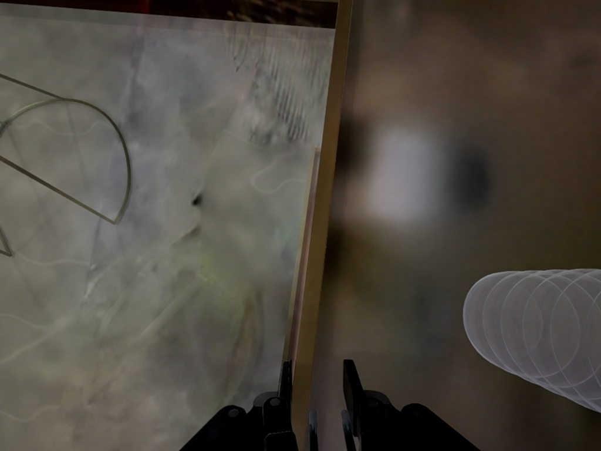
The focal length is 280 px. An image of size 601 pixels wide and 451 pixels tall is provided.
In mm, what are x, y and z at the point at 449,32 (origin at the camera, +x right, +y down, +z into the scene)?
(125, -161, 232)

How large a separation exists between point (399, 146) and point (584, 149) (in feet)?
0.459

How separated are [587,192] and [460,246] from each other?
0.348ft

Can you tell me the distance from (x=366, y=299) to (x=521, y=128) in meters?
0.179

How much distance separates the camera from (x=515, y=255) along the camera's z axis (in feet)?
0.647

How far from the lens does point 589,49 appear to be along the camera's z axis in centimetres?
22.8

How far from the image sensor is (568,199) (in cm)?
20.5

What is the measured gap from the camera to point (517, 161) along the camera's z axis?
21.0cm

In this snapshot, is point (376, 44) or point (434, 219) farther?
point (376, 44)

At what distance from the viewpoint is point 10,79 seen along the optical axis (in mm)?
775

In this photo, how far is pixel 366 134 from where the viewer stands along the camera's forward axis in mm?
216

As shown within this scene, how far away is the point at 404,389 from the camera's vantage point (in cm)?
18.2

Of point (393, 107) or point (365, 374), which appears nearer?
point (365, 374)

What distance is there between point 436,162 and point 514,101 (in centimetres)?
8.3

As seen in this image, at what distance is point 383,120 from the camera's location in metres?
0.218

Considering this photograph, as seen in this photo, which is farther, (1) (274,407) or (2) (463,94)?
(2) (463,94)

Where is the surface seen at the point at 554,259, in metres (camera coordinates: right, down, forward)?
(0.180, 0.024, 0.197)
